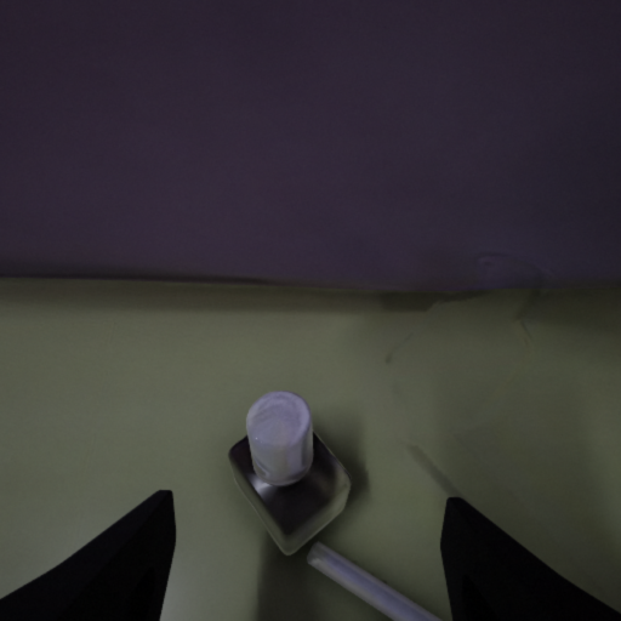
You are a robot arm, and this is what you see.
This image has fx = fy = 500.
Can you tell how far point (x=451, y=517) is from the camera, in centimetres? 10.2 centimetres from the camera.
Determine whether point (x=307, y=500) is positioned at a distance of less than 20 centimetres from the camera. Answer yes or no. Yes
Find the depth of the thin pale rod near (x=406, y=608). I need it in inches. Maybe 5.9 inches.
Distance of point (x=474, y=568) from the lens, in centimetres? It's roughly 8.8 centimetres from the lens.
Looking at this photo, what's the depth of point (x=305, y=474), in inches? About 5.6 inches from the camera.
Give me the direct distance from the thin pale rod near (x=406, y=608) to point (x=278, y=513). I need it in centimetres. About 5.0 centimetres.
